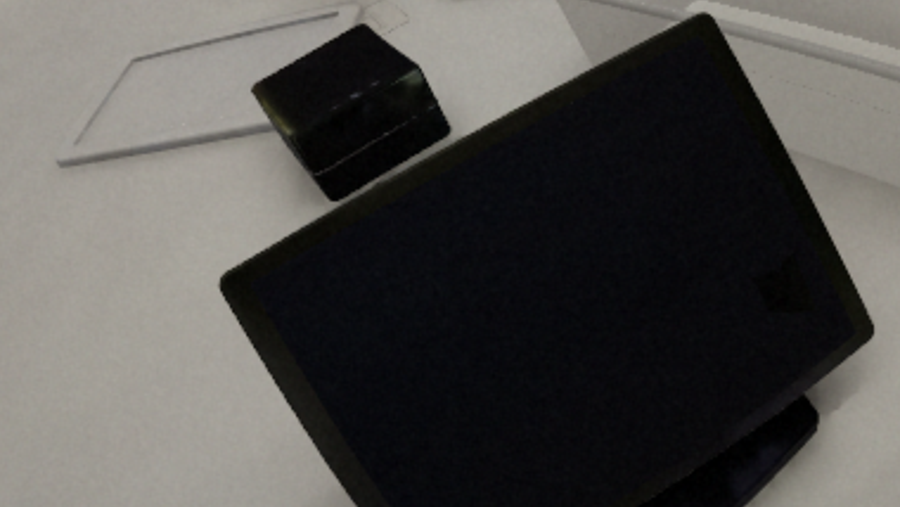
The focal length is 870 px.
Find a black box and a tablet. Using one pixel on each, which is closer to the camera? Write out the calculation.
Black box: at (325, 105), depth: about 64.0 cm
Tablet: at (536, 273), depth: about 37.3 cm
Comparison: 37.3 < 64.0
Closer: tablet
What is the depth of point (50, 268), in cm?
71.5
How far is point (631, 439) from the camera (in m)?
0.38
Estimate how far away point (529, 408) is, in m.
0.37
